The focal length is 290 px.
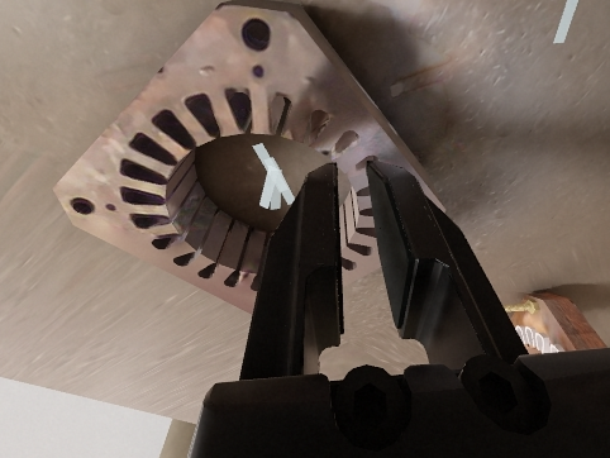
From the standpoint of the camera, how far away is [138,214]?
135 millimetres

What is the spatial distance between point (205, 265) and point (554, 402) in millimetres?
152

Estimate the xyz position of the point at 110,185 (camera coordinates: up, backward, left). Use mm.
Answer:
(21, -124, 74)

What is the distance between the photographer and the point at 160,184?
12.3 centimetres

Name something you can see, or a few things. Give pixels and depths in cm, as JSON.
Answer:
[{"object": "empty stator core", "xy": [157, 200], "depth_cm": 13.3}]

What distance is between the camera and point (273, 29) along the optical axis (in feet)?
0.25

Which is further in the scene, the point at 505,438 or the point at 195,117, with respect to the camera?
the point at 195,117

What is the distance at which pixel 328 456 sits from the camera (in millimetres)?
21

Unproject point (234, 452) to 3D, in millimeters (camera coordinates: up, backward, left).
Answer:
(-13, -22, 4)

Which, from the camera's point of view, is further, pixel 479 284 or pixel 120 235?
pixel 120 235

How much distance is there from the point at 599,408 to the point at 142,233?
0.15 m

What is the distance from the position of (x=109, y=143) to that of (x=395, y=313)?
0.11 meters

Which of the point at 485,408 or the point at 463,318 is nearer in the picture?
the point at 485,408

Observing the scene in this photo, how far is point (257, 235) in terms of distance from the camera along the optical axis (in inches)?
7.05

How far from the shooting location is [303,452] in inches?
0.85

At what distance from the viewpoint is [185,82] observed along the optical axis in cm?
9.2

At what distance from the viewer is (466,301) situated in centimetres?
4.3
